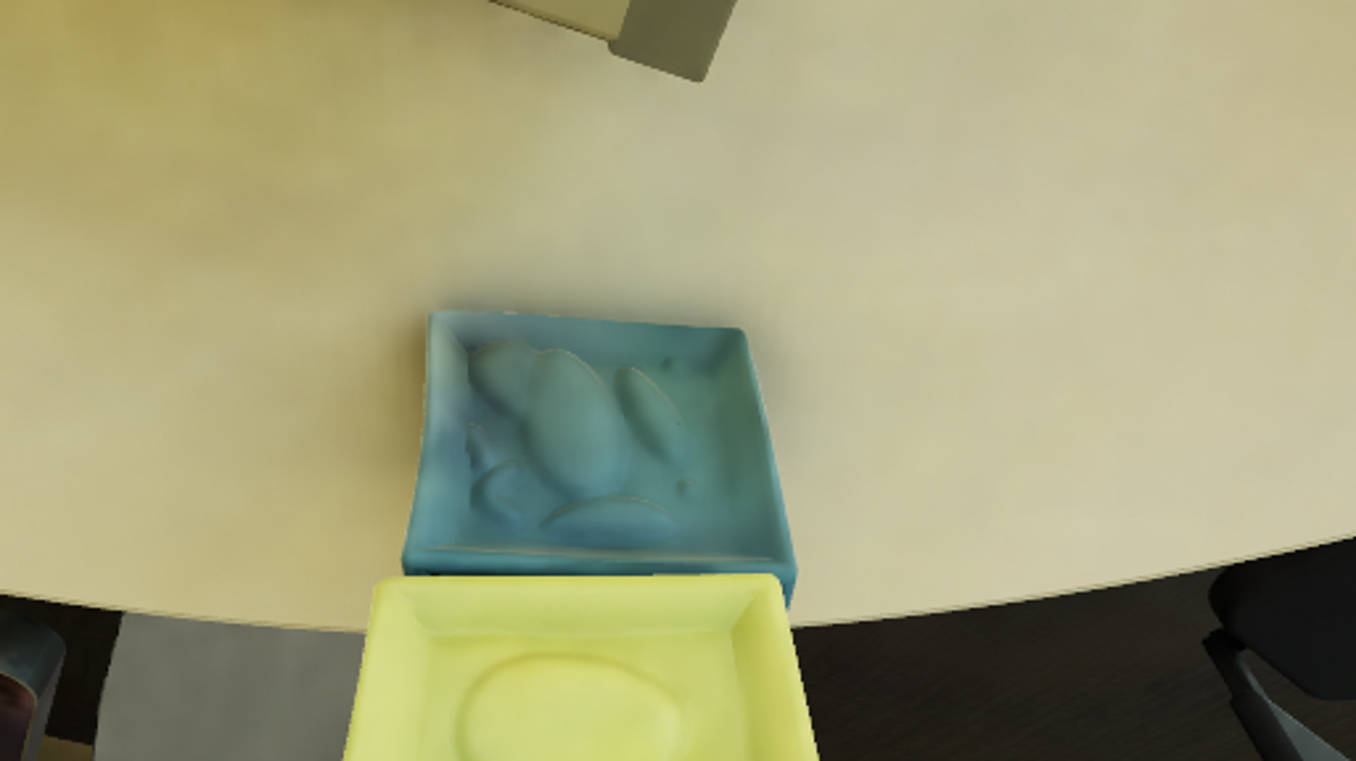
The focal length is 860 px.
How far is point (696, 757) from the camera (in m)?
0.10
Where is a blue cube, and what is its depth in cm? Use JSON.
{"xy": [498, 479], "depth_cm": 13.0}
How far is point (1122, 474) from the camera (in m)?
0.18
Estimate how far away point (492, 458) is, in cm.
13.3
